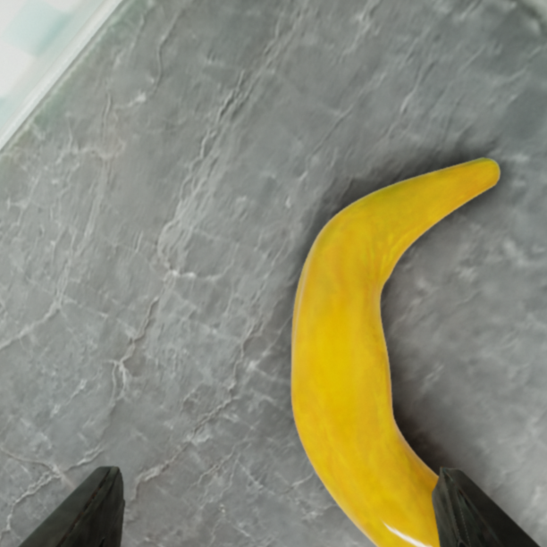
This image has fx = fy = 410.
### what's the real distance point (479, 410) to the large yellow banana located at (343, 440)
60 millimetres

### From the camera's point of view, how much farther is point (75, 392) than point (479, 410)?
52 millimetres

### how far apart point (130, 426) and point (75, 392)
34 millimetres

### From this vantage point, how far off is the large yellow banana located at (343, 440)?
129 millimetres

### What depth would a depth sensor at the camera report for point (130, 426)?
198 millimetres

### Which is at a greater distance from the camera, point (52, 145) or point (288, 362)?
Point (52, 145)

